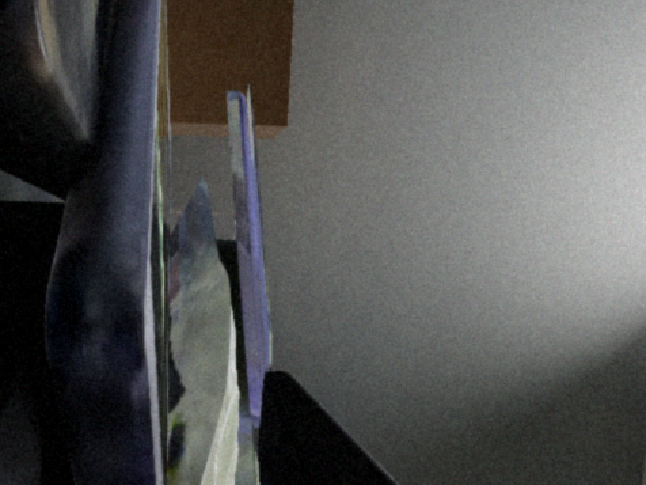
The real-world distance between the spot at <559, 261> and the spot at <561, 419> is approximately 149mm.
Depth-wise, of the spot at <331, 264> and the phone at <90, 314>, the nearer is the phone at <90, 314>.
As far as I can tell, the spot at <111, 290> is 66mm from the camera.
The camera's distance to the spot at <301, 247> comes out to 656mm.
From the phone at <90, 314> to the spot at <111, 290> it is 3mm.
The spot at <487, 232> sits 680mm from the camera.
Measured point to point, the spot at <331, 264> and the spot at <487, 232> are 144mm apart.
